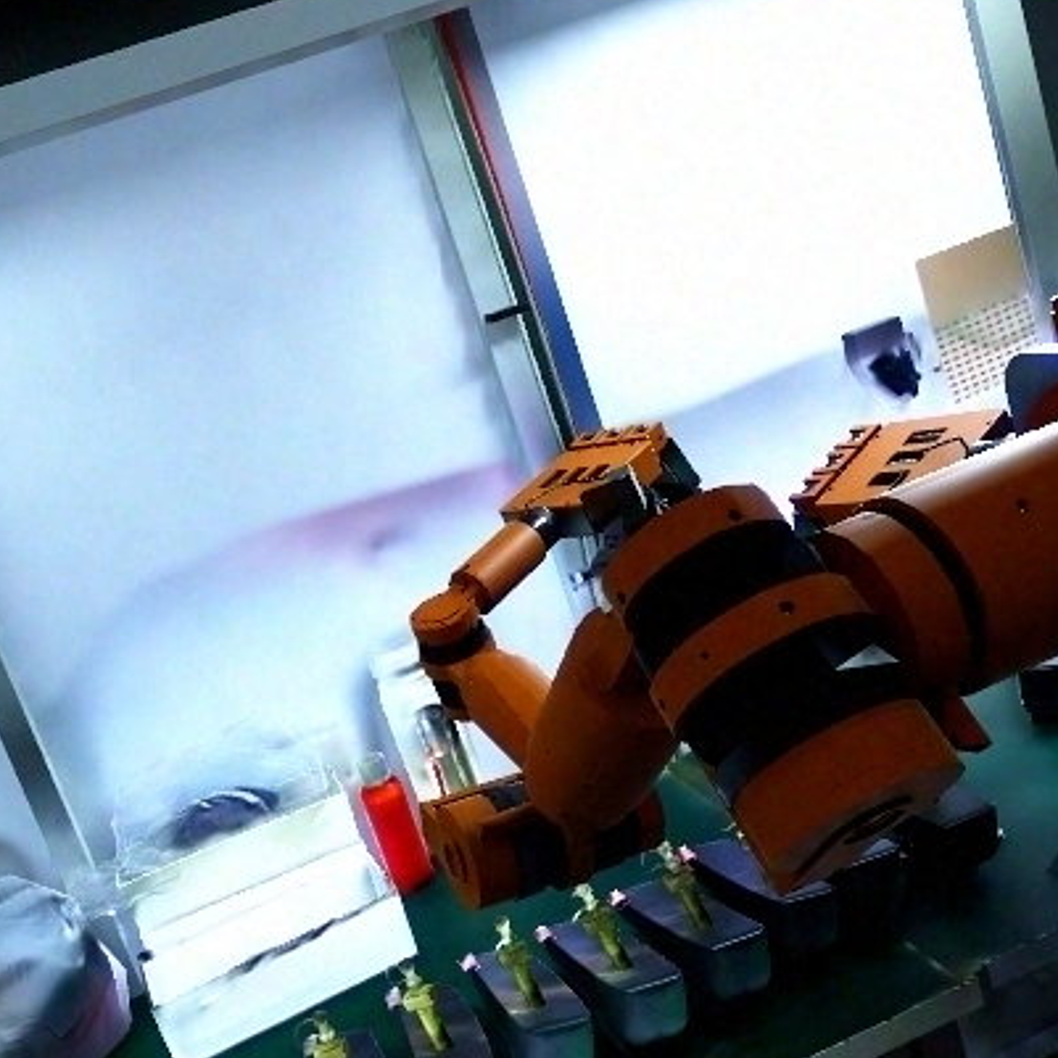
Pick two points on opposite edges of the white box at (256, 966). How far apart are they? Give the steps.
Physical span ≈ 25.8 cm
Edges: (153, 1018), (398, 895)
Span in pixels = √((398 − 153)² + (1018 − 895)²) = 274 px
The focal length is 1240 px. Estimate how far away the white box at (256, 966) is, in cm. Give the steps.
Distance = focal length × physical span ÷ span in pixels = 1240 × 25.8 ÷ 274 = 116.8 cm
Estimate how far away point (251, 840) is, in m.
1.291
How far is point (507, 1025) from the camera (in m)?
0.993
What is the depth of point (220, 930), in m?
1.297
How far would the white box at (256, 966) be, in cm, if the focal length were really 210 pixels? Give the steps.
Distance = focal length × physical span ÷ span in pixels = 210 × 25.8 ÷ 274 = 19.8 cm
